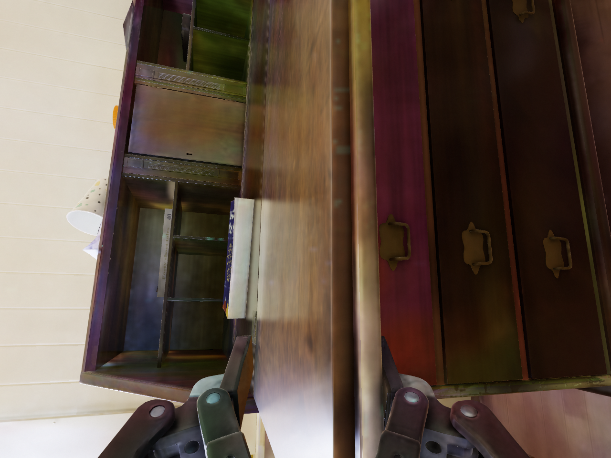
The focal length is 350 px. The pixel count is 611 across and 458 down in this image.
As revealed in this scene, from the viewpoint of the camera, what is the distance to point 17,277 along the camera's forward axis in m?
0.828

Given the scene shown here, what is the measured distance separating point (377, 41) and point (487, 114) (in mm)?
248

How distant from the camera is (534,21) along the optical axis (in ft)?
2.489

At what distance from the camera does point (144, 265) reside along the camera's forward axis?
885 mm

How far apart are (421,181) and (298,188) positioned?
15.68 inches

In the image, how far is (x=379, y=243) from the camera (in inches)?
21.12

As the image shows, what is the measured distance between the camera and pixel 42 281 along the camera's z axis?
2.758 ft

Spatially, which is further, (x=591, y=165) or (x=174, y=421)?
(x=591, y=165)

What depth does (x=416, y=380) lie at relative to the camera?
143mm

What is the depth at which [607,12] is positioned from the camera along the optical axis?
0.833 metres

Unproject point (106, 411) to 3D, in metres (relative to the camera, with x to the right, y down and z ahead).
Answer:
(-0.471, 0.433, 0.827)

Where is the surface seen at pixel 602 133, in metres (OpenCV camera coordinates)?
(0.700, -0.224, 0.824)

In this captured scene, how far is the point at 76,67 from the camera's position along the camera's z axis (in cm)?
96.3

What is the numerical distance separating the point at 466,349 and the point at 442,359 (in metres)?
0.043

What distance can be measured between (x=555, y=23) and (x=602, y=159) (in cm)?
33.0

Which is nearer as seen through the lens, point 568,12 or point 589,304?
point 589,304

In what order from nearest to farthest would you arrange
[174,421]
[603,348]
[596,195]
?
[174,421]
[603,348]
[596,195]
